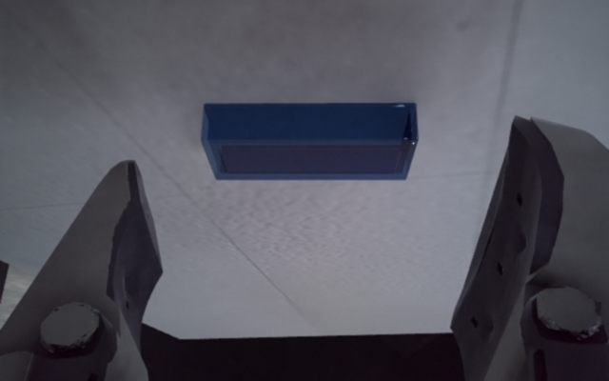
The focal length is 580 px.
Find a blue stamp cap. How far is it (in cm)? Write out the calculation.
Location: (317, 150)
Edges: (201, 141), (418, 141)
Apparent size = 418 - 201 = 217 px
Physical size ≈ 4.8 cm
Depth = focal length · physical size / apparent size = 580 · 4.8 / 217 = 12.8 cm
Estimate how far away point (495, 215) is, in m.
0.109
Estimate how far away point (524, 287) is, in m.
0.082
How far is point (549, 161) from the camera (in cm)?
8.5
